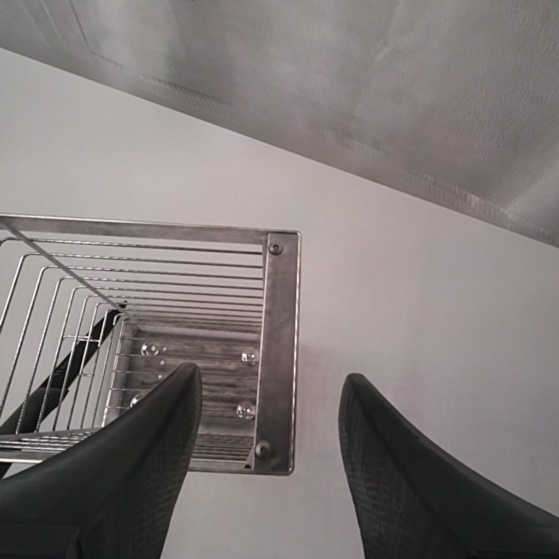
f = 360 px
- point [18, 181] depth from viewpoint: 39.5 centimetres
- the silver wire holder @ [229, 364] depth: 35.0 centimetres
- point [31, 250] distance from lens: 36.9 centimetres
